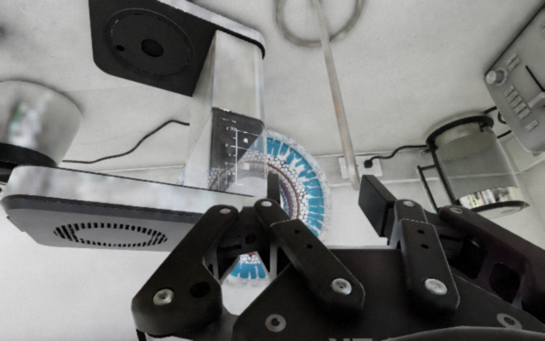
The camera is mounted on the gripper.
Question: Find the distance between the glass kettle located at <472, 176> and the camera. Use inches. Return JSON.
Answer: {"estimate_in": 25.9}

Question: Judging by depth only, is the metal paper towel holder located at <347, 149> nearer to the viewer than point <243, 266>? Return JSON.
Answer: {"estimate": true}

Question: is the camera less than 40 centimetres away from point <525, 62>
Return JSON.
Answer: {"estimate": false}

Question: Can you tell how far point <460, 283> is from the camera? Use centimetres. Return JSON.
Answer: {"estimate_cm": 8.3}

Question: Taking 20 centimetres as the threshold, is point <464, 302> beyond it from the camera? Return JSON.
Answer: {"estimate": false}

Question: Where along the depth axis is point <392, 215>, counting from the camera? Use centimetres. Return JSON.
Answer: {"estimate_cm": 12.9}

